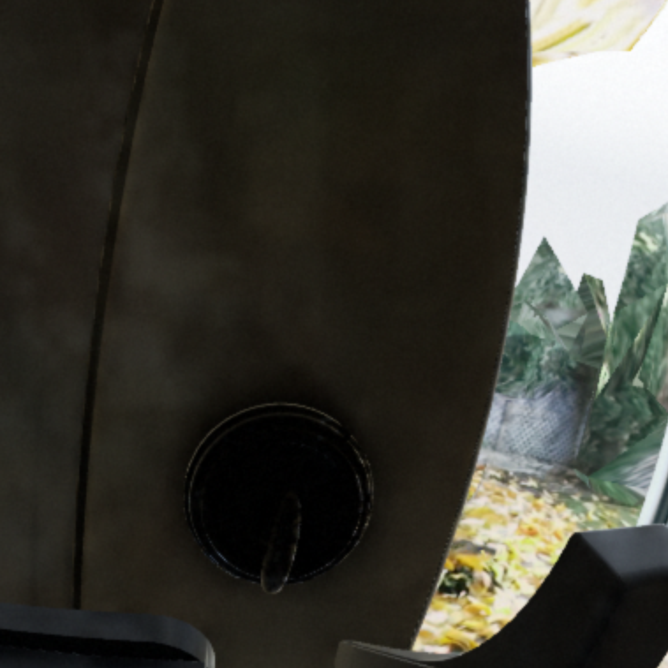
Prompt: Please give distance of pixel x=25, y=51 from pixel x=94, y=311. Answer in m. Return JSON.
Response: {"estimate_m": 0.100}

Prompt: camera to pixel x=307, y=541 distance pls
Answer in m. Return JSON.
Response: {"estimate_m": 0.151}

Prompt: Which is at less depth: pixel x=94, y=311 or pixel x=489, y=208? Return JSON.
Response: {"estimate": "pixel x=94, y=311"}

Prompt: How far away from the viewer does pixel x=363, y=316 sit? Answer in m. Return JSON.
Response: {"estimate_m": 0.161}

Prompt: Work out how far pixel x=489, y=208 is from pixel x=307, y=541. Answer in m. Return JSON.
Response: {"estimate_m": 0.126}

Prompt: Give the depth of pixel x=272, y=328 relative to the camera. Answer in m. Return JSON.
Response: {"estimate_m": 0.156}

Prompt: Camera distance of pixel x=25, y=51? Answer in m. Return JSON.
Response: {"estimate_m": 0.137}

Prompt: How much distance separates the camera from pixel x=311, y=289? Answer in m. Return JSON.
Response: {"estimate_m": 0.158}

